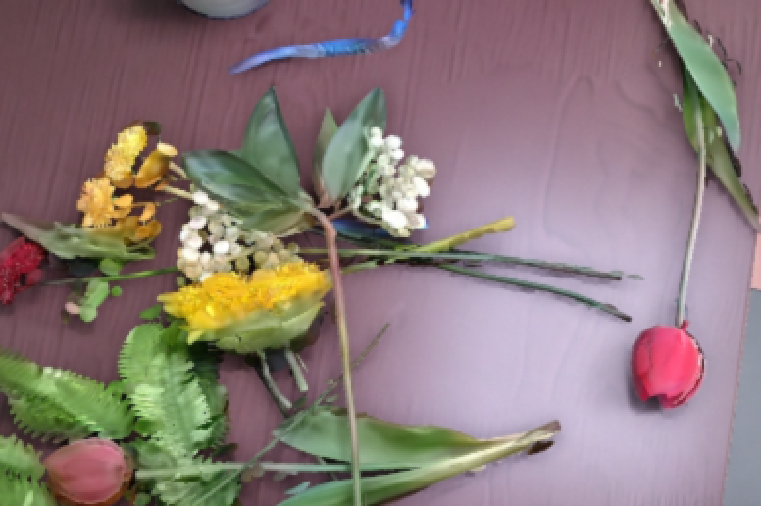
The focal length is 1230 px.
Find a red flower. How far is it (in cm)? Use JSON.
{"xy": [18, 263], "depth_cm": 69.7}
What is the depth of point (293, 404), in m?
0.697
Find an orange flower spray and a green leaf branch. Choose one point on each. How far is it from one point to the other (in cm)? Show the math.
Orange flower spray: at (91, 201), depth ≈ 70.0 cm
Green leaf branch: at (242, 189), depth ≈ 65.3 cm
Difference across the image ≈ 9.4 cm
Depth difference = 70.0 − 65.3 = 4.7 cm
Total distance = √(difference across the image² + depth difference²) = √(9.4² + 4.7²) = 10.5 cm
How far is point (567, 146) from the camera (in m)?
0.733
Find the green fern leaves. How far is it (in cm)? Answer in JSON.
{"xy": [163, 369], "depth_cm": 68.9}
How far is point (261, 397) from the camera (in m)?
0.706
